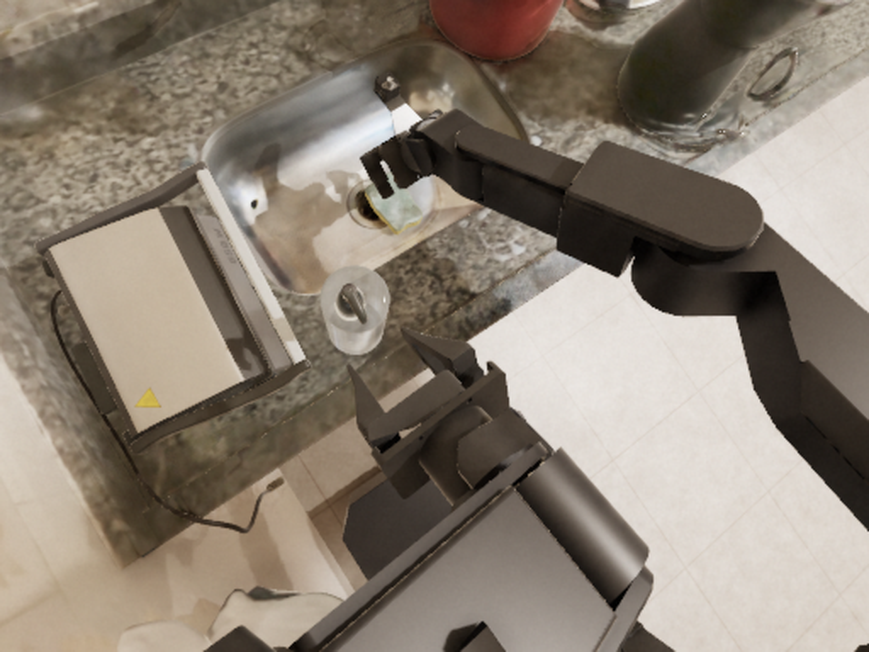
Do you know how wide the clear soap bottle is in m? Roughly is fine.
0.07
